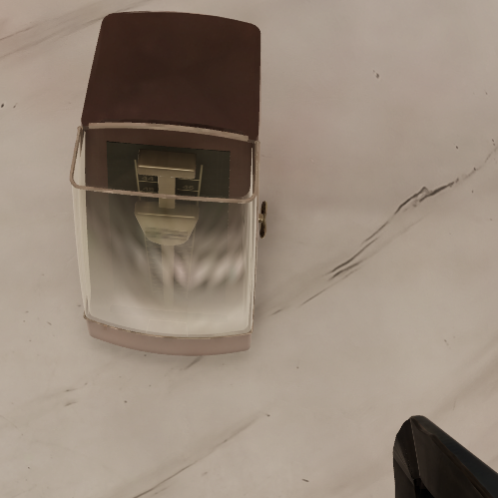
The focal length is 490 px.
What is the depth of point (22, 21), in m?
0.339
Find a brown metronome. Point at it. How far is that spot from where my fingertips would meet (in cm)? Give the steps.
Where the fingertips would meet: pixel (192, 455), depth ≈ 9.3 cm
Brown metronome: pixel (176, 83), depth ≈ 9.5 cm
Ahead = object depth - fingertip depth = 9.5 - 9.3 = 0.2 cm
Right of the fingertips ≈ -0.3 cm
Down from the fingertips ≈ -7.7 cm
Straight-line distance = sqrt(ahead^2 + right^2 + down^2) = sqrt(0.2^2 + (-0.3)^2 + (-7.7)^2) = 7.7 cm
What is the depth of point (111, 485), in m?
0.242
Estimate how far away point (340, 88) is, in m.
0.330
